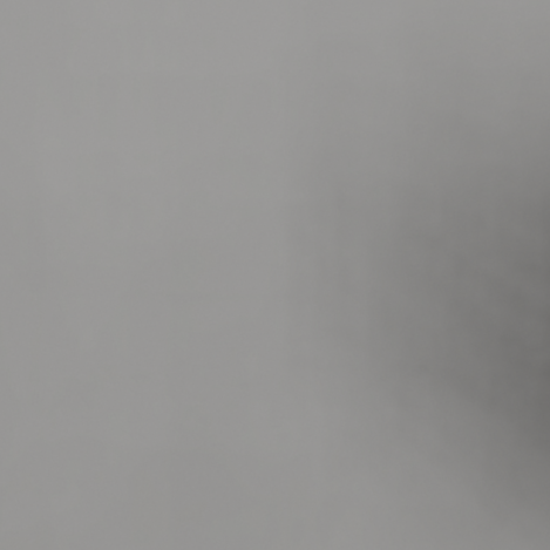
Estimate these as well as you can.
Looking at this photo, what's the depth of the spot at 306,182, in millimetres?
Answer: The spot at 306,182 sits about 141 millimetres away.
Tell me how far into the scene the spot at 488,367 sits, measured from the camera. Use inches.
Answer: The spot at 488,367 sits about 5.5 inches away.
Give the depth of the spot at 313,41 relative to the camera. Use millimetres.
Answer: The spot at 313,41 sits about 135 millimetres away.
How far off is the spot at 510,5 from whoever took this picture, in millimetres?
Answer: Roughly 124 millimetres from the viewpoint.
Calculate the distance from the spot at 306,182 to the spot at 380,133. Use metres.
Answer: 0.012 metres
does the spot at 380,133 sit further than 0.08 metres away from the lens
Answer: Yes
